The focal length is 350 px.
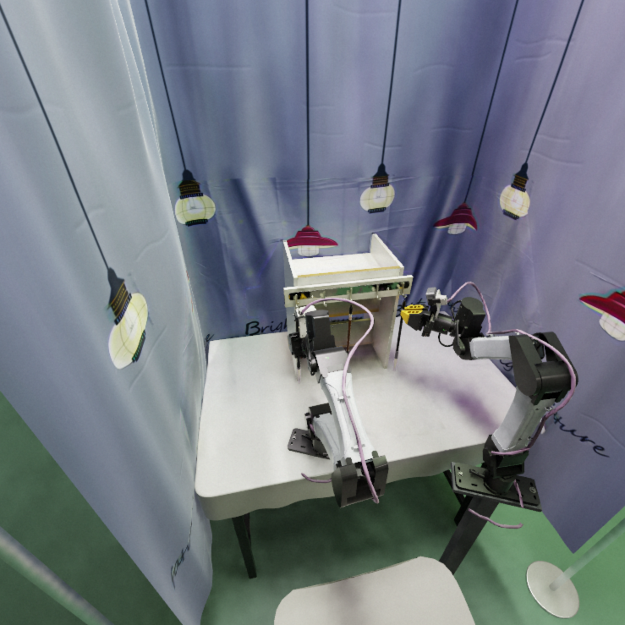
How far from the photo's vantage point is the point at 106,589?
4.409ft

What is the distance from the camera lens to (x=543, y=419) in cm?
72.7

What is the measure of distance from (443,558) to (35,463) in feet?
6.28

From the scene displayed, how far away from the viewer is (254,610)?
1288 millimetres

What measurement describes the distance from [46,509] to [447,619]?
1.68 meters

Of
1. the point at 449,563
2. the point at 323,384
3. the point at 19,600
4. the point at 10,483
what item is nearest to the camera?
the point at 323,384

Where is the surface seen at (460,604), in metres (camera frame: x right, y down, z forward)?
(0.394, 0.776, 0.926)

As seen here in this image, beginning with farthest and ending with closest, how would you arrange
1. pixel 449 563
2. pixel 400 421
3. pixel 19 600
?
pixel 19 600, pixel 449 563, pixel 400 421

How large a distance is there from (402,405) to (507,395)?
360 mm

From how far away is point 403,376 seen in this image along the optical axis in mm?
1221

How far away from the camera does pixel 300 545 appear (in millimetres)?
1458

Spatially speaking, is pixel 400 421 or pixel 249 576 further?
pixel 249 576

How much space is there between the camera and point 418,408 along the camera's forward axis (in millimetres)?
1112

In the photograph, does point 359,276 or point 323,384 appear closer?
point 323,384

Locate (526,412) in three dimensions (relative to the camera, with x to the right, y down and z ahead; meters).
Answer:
(0.453, 0.212, 0.734)

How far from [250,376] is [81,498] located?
44.20 inches

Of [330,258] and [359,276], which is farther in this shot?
[330,258]

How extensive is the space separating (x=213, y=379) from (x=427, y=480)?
116.1 cm

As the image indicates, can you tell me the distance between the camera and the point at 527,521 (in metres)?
1.52

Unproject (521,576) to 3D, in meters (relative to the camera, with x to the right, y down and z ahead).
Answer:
(0.821, 1.037, 1.363)

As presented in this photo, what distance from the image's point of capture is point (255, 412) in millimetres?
1101

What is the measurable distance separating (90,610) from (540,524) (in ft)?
5.56

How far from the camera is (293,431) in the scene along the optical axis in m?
1.03
